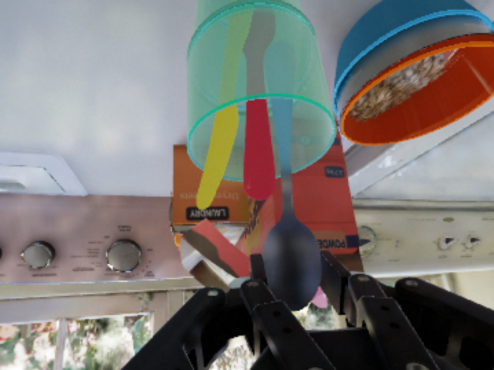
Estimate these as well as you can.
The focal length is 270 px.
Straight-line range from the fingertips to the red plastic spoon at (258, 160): seventy-six millimetres.
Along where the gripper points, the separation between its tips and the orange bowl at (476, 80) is ninety-four millimetres.
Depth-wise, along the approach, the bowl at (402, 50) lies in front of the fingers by fifty-two millimetres.
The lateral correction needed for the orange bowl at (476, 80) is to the right.
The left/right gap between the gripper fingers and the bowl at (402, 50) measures eighty-two millimetres right.
